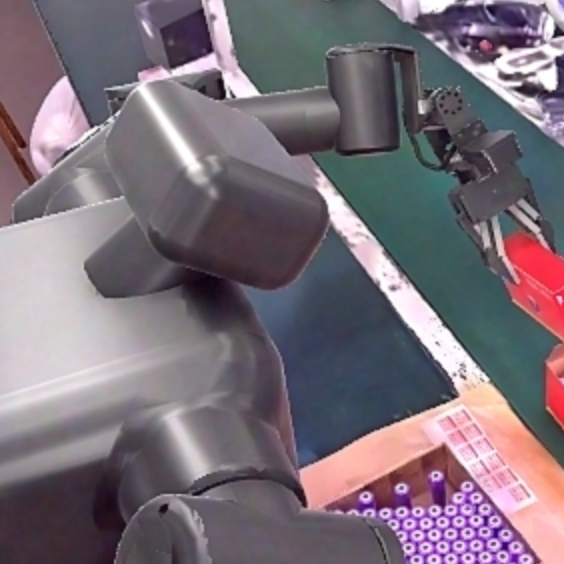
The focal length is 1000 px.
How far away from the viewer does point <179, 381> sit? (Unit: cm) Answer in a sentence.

Point <179, 381> appears at a camera distance of 60.6 centimeters.

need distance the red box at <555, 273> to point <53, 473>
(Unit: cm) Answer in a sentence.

The 3D distance between the red box at <555, 273> and point <53, 473> comes to 65.9 centimeters.

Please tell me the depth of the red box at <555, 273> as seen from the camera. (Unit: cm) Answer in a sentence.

Seen from the camera, the red box at <555, 273> lies at a depth of 107.9 centimeters.

